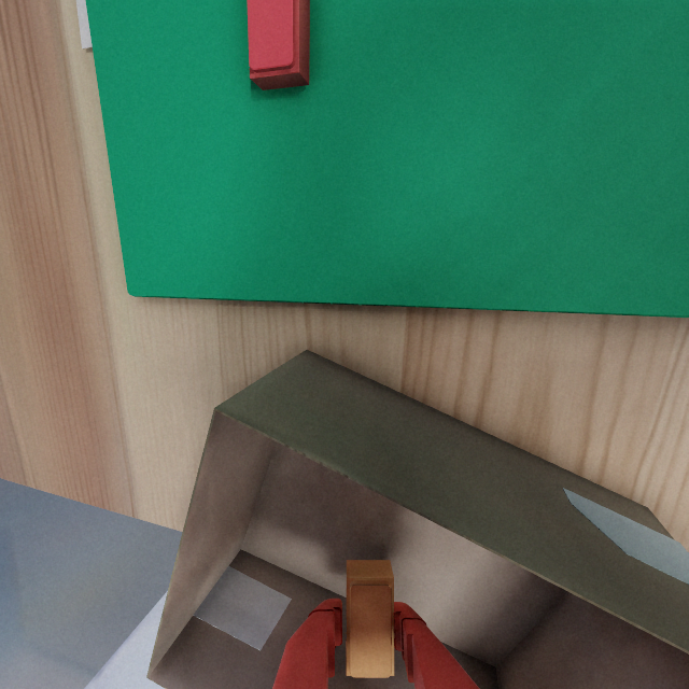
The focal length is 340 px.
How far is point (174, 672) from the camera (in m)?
0.12
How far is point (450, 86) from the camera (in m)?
0.09
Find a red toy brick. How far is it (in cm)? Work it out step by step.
Location: (282, 31)
Edges: (248, 45), (309, 45)
Span in the image = 309 - 248 = 61 px
Physical span ≈ 1.7 cm
Distance = focal length · physical span / span in the image = 340 · 1.7 / 61 = 9.5 cm
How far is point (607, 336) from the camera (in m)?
0.10
